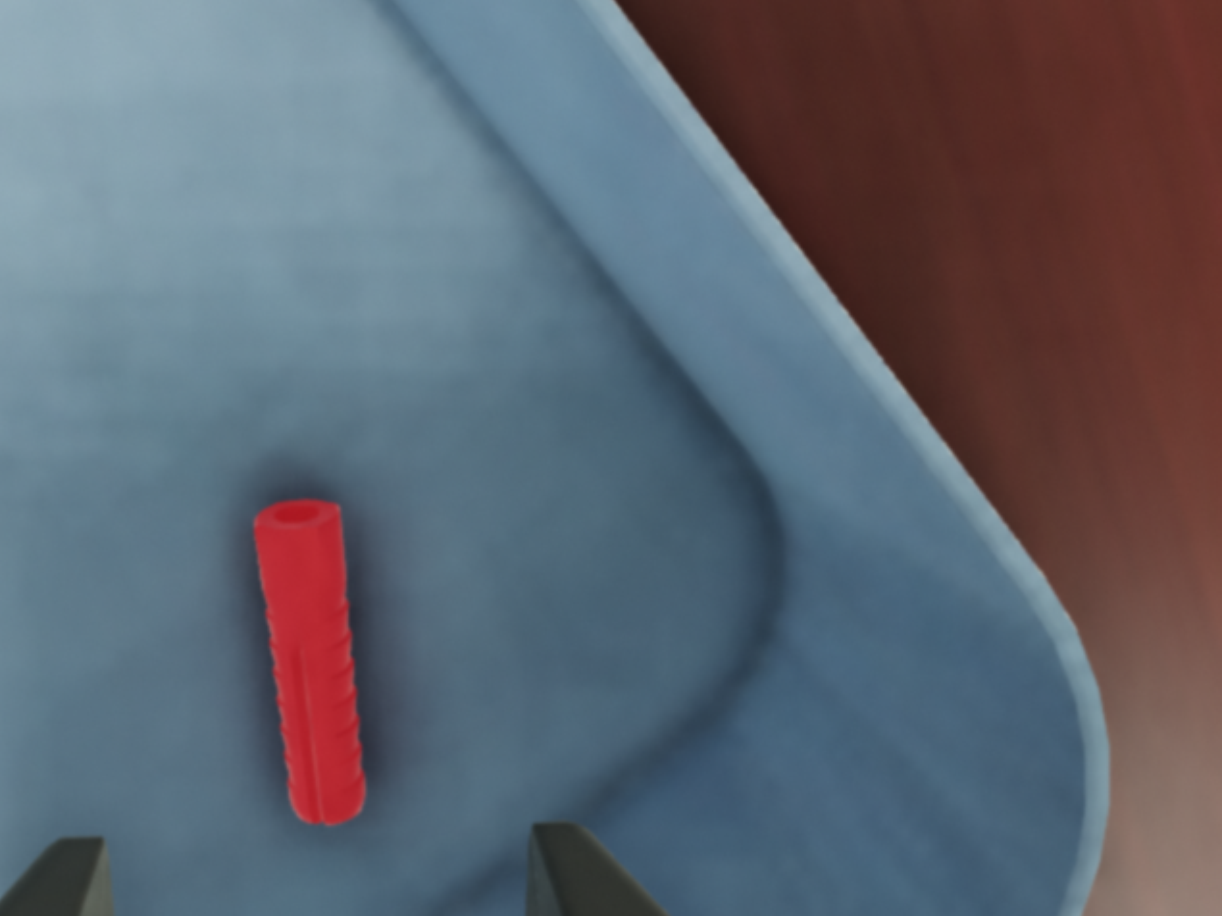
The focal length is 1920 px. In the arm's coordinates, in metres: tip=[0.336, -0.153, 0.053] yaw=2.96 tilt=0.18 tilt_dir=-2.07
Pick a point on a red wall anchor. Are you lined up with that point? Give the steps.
Red wall anchor: at (291, 564)
Spot straight below the gripper: (294, 688)
Offset right in the image ≈ -0.001 m
Offset up in the image ≈ 0.010 m
Image right, in the arm's axes = (cos(yaw), sin(yaw)) = (cos(2.96), sin(2.96)) = (-0.984, 0.181)
Image up, in the arm's axes = (-sin(yaw), cos(yaw)) = (-0.181, -0.984)
Move = offset right · image right + offset up · image up = -0.001 · (-0.984, 0.181) + 0.010 · (-0.181, -0.984) = (-0.001, -0.010) m
New position = tip + move = (0.336, -0.153) + (-0.001, -0.010) = (0.335, -0.163) m
Length of the move = √((-0.001)² + (-0.010)²) = 0.010 m
Lined up (within 0.02 m)? 0.010 < 0.02, so yes
